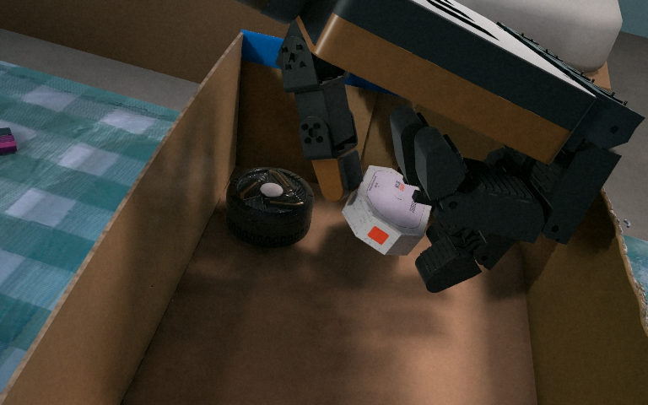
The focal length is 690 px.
What distance is the spot at <436, 353> from the camera at? 40.8 centimeters
Tell me: the spot at <183, 367> or the spot at <292, 152>, which is nearer the camera? The spot at <183, 367>
What is the true 3D distance from the spot at <119, 175> to the spot at <292, 152>? 12.7 centimeters
Checking: how far is the spot at <619, 186> from my camera right now? 190.8 centimeters
If you stretched a string from the spot at <488, 400> straight to the spot at <183, 367>, how long would it be? 17.1 centimeters
The spot at <488, 400> or the spot at <119, 175>: which one is farther away from the camera? The spot at <119, 175>
Need depth of the spot at <160, 261> from the camera. 37.6 centimeters
Distance, the spot at <160, 261> to the spot at <619, 186>? 178.4 centimeters
